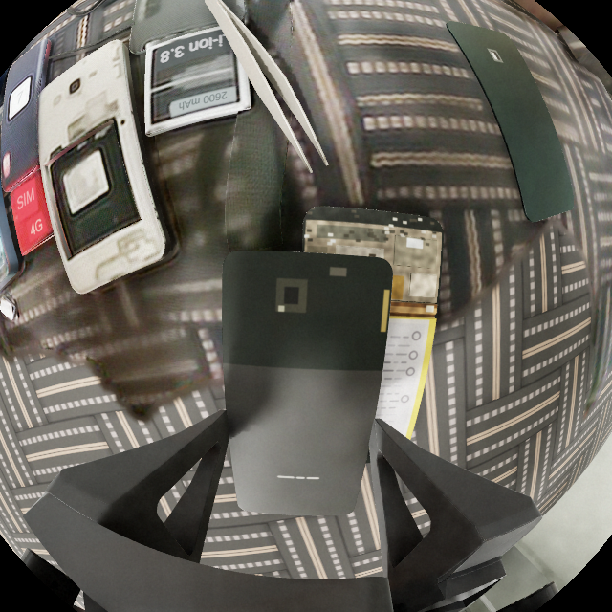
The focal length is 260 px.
- Operator here: in the gripper camera, should I jog up or down to aim at the silver metal tweezers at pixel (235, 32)? Tell me briefly.
- Up, as the camera sees it.
- Check the distance from my fingertips to the dark green phone cover at pixel (542, 161). Tell me briefly.
- Estimated at 21.6 cm.
- sideways and vertical correction to aim the gripper at the white open phone at pixel (88, 121)? Tell me briefly.
- Jog 11.3 cm to the left and 15.1 cm up.
- Camera distance of the white open phone at pixel (88, 121)? Tell me briefly.
- It's roughly 8.0 cm from the lens.
- Does the end effector need a leftward or rightward shift to align with the silver metal tweezers? Tell me briefly.
- left
- Tell me the along-axis distance from the gripper's tips to the silver metal tweezers. Tell me briefly.
- Looks like 1.8 cm.
